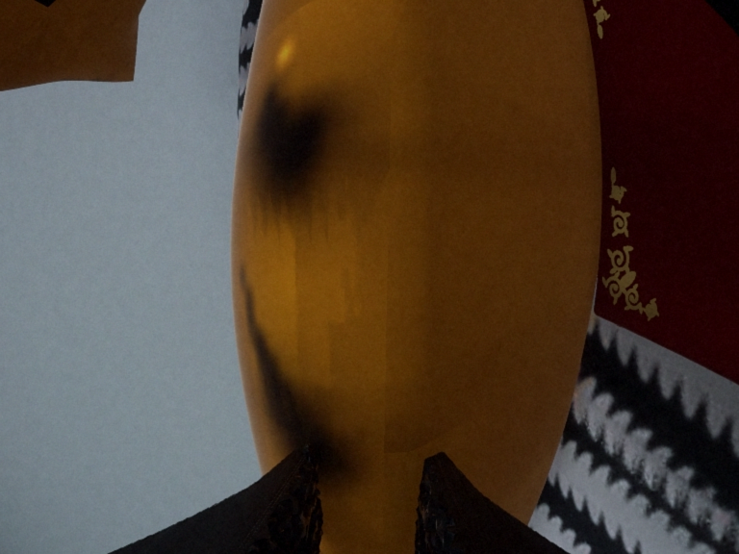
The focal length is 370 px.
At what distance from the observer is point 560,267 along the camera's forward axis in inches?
4.13

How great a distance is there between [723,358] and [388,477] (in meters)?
0.10

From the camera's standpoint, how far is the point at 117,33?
256mm

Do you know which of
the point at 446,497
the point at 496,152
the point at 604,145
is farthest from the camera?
the point at 604,145

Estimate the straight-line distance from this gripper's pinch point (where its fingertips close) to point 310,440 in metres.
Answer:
0.03

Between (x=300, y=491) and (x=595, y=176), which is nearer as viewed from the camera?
(x=300, y=491)

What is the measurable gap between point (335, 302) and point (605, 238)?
11.4 centimetres

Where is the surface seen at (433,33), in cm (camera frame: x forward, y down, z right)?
(6.1, -4.9, 1.3)

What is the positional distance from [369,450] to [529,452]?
81 mm

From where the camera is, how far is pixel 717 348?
0.07 meters

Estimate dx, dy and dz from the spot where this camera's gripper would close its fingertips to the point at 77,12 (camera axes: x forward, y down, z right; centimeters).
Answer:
(8.1, -26.4, -23.9)

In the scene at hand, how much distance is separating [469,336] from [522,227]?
32mm

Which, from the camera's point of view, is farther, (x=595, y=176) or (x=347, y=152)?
(x=595, y=176)

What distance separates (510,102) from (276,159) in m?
0.06

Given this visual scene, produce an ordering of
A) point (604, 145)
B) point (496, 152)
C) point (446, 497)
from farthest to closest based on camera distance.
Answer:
point (604, 145) → point (496, 152) → point (446, 497)

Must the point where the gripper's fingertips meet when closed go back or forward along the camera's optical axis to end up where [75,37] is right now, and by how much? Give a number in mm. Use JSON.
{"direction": "forward", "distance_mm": 104}

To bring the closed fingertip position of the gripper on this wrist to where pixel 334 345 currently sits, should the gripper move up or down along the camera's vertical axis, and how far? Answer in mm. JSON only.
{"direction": "up", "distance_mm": 35}

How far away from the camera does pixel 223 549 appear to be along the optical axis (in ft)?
0.12

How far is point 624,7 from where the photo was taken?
0.272 feet

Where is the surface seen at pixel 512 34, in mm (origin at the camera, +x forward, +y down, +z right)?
(78, -65, 38)

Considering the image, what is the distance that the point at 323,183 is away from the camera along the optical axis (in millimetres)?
64

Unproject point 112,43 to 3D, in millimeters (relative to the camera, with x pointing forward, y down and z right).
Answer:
(262, -245, -271)

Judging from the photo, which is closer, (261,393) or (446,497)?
(446,497)

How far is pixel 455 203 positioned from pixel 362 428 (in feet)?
0.16

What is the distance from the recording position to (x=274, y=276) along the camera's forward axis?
7.4 cm

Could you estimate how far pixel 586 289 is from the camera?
0.12 m

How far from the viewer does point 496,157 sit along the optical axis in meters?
0.08
